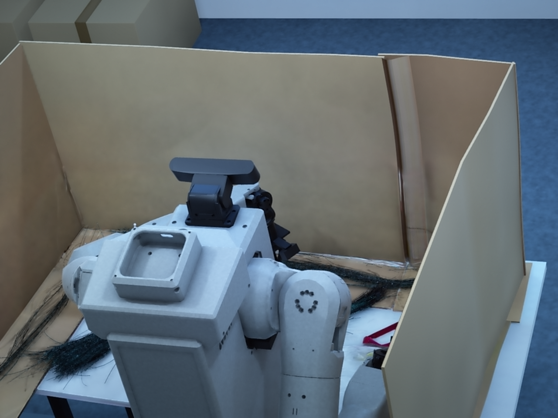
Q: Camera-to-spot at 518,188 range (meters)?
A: 3.29
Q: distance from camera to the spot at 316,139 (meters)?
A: 3.42
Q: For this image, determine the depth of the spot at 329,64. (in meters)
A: 3.27
